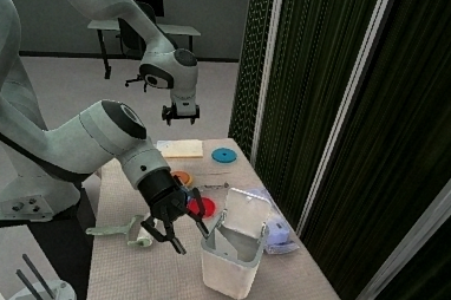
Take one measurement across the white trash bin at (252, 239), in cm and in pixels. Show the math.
Actual span ≈ 26.2 cm
Edges: (217, 290), (249, 193)
Span in the image = √((249 − 217)² + (290 − 193)²) = 102 px
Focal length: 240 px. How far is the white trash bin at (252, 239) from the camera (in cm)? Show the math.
Distance from the camera = focal length × actual span ÷ span in the image = 240 × 26.2 ÷ 102 = 61.6 cm
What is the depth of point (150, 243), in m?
0.720
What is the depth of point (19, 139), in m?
0.361
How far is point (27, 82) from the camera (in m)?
0.637
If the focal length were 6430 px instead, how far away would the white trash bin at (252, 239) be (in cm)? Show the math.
Distance from the camera = focal length × actual span ÷ span in the image = 6430 × 26.2 ÷ 102 = 1651.6 cm
